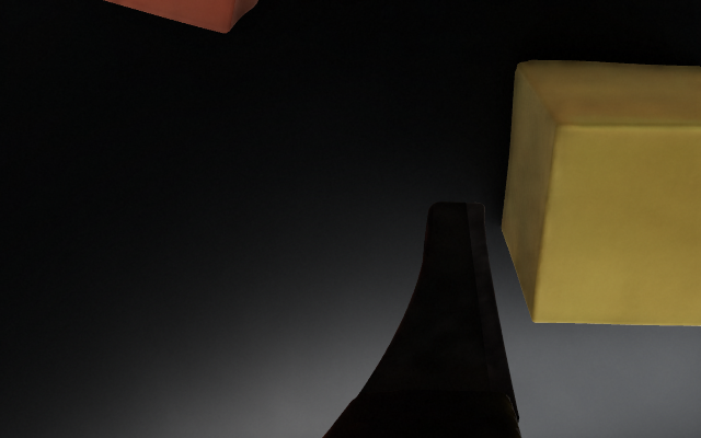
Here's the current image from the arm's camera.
From the viewpoint of this shot, is pixel 94,307 under 0.1 m away? Answer yes or no.
Answer:
No.
How far away from the viewer does pixel 699,100 sit in m?
Answer:
0.126
Calculate the distance from pixel 666,297 to pixel 689,244. Report lengths in m.
Answer:
0.010
Give the depth of pixel 689,244 relative to the camera. Report lengths in m.
Answer:
0.124
